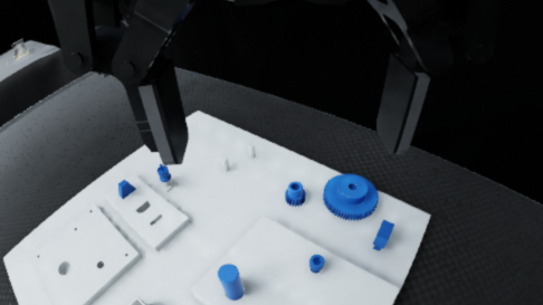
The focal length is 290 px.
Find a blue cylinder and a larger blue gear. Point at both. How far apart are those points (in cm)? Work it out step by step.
Blue cylinder: pixel (235, 284), depth: about 20.1 cm
Larger blue gear: pixel (344, 201), depth: about 30.0 cm
Difference across the image: about 11.4 cm
Depth difference = 30.0 - 20.1 = 9.9 cm
Total distance = sqrt(difference across the image^2 + depth difference^2) = sqrt(11.4^2 + 9.9^2) = 15.1 cm
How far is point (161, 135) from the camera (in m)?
0.097
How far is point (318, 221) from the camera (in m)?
0.296
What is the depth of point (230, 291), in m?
0.206
